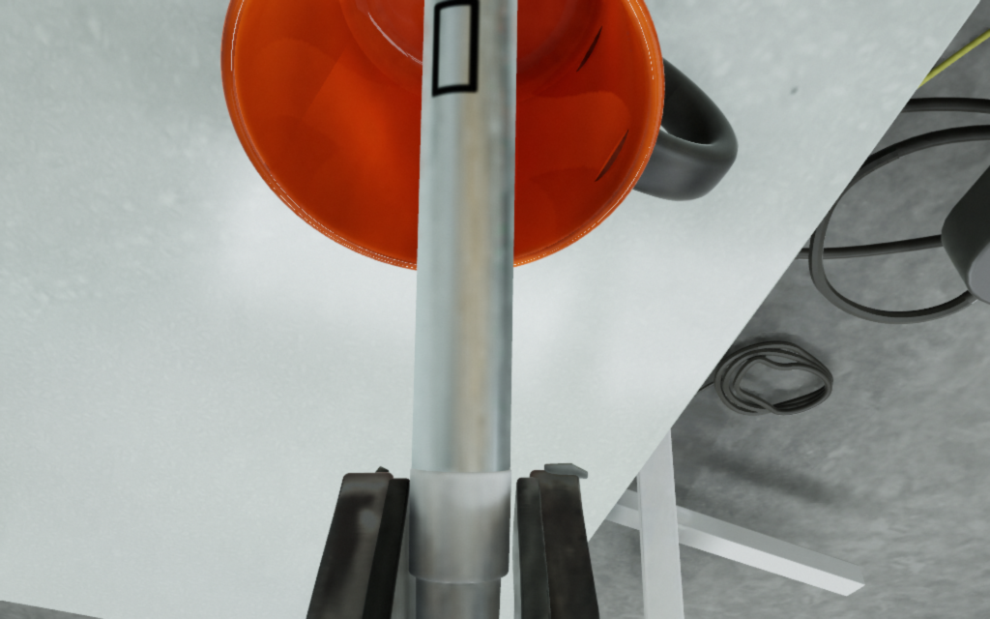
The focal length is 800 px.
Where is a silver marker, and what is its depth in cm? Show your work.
Position in the image: (462, 187)
Opposite edges: (415, 308), (512, 310)
Span in pixels = sqrt((512 - 415)**2 + (310 - 308)**2) = 97 px
Actual span ~ 1.0 cm
Depth = focal length * actual span / span in pixels = 800 * 1.0 / 97 = 8.2 cm
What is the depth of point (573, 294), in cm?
30.3
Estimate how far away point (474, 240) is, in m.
0.083
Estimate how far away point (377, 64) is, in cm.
22.9
